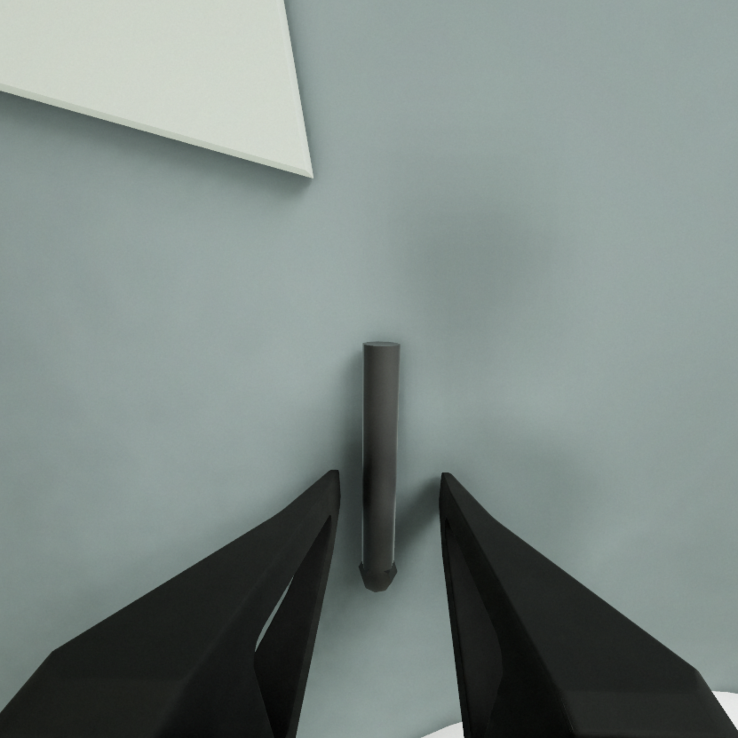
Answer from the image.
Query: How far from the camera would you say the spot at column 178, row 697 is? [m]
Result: 0.036
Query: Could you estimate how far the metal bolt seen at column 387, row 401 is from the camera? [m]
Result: 0.094
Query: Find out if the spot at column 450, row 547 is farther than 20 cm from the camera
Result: No.
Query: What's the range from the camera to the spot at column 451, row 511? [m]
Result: 0.086
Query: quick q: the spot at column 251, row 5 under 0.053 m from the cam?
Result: No.
